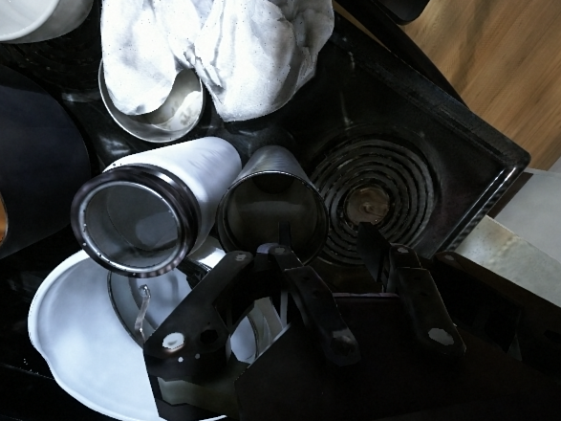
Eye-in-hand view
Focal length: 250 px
From this vantage point, how far off is the white bottle at (x=161, y=207)?
=> As far as I can tell, the white bottle at (x=161, y=207) is 24.0 cm from the camera.
Is it more than 10 cm from the camera to point (x=114, y=14)?
=> Yes.
I need to know which is nearer the camera, point (x=407, y=6) or point (x=443, y=318).
=> Of point (x=407, y=6) and point (x=443, y=318), the shallower in depth is point (x=443, y=318).
